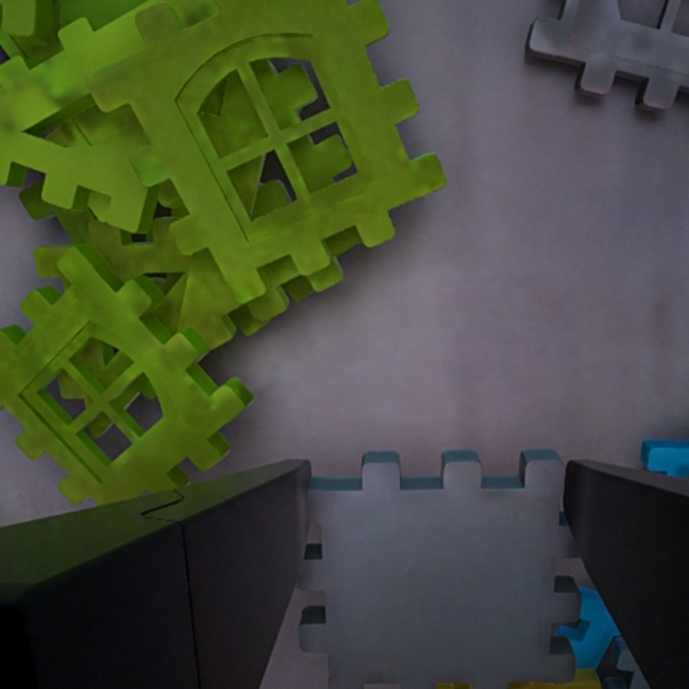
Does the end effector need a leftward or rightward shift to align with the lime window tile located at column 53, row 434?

left

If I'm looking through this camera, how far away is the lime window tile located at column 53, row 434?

13.6cm

